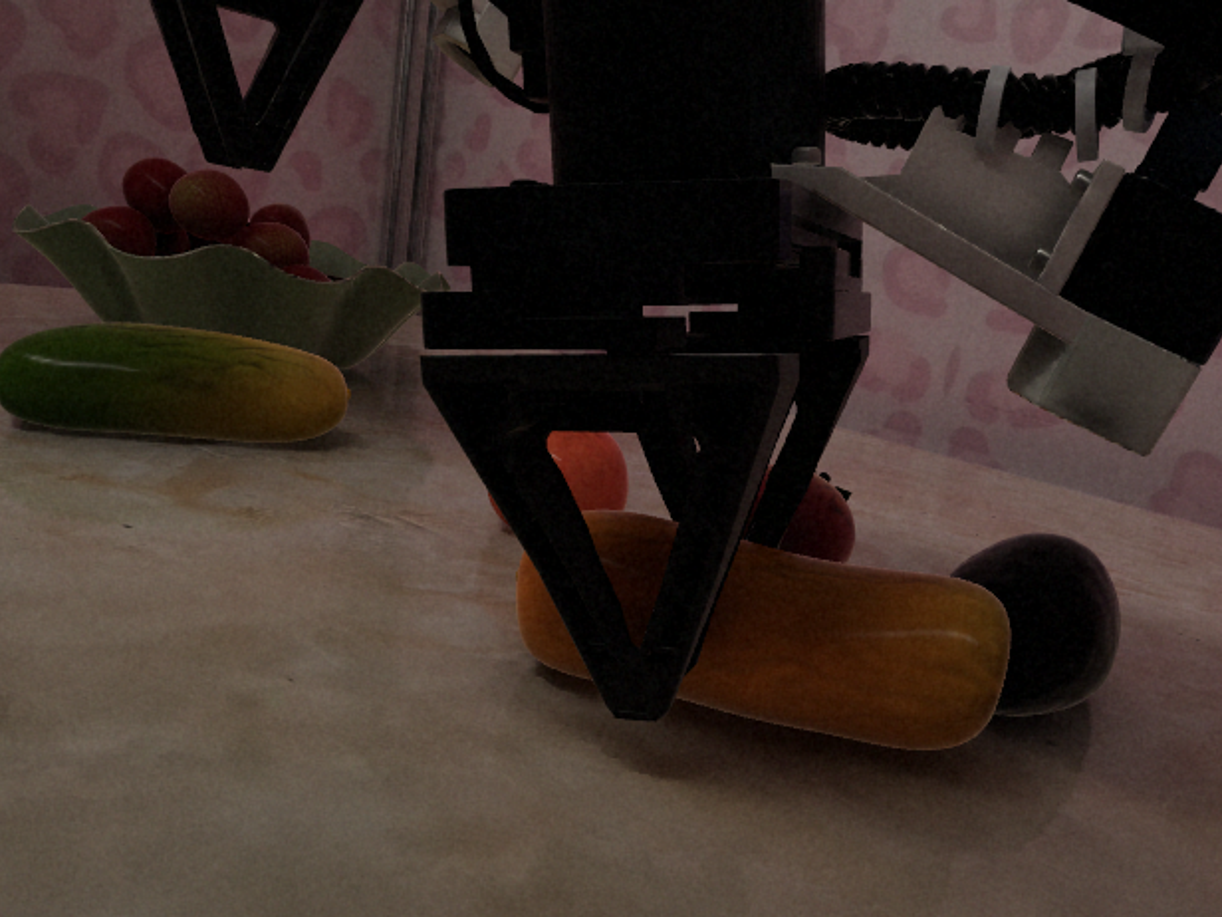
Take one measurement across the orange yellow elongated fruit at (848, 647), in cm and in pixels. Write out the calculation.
Physical size ~ 4.1 cm
Edges: (831, 734), (865, 565)
Apparent size = sqrt((865 - 831)**2 + (734 - 565)**2) = 172 px
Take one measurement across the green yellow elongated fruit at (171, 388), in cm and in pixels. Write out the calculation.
Physical size ~ 4.2 cm
Edges: (168, 436), (176, 327)
Apparent size = sqrt((176 - 168)**2 + (436 - 327)**2) = 109 px
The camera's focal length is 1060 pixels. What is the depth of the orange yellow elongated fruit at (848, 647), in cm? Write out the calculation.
Depth = focal length * physical size / apparent size = 1060 * 4.1 / 172 = 25.3 cm
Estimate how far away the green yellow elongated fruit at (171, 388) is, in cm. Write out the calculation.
Depth = focal length * physical size / apparent size = 1060 * 4.2 / 109 = 40.8 cm
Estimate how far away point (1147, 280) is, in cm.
19.7
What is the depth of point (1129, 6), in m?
0.015
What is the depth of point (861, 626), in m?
0.241
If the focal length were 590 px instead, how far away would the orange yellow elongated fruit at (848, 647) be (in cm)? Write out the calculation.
Depth = focal length * physical size / apparent size = 590 * 4.1 / 172 = 14.1 cm
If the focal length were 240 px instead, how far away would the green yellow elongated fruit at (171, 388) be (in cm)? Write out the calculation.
Depth = focal length * physical size / apparent size = 240 * 4.2 / 109 = 9.2 cm
